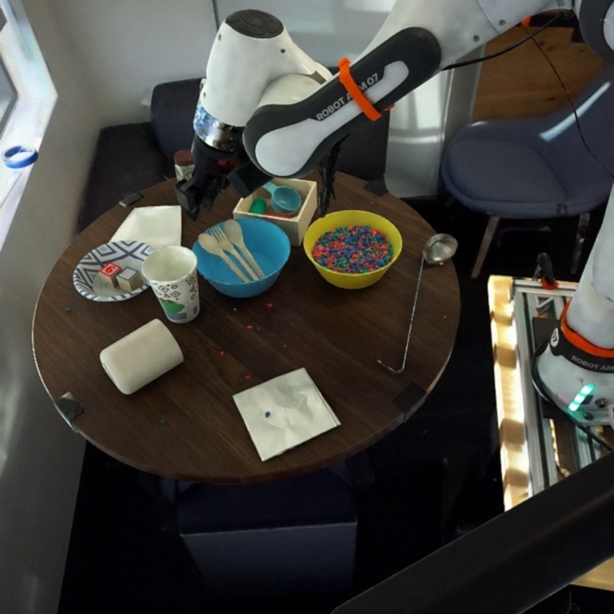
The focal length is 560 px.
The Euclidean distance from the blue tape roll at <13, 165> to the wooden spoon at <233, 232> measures 96.0 cm.
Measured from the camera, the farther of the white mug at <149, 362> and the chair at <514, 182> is the chair.
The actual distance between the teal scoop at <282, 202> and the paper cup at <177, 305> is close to 35.8 cm.
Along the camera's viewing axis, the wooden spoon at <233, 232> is 105.5 cm out.
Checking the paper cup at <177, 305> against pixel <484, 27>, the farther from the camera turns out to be the paper cup at <177, 305>.
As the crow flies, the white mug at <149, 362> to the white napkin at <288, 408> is 22.0 cm.
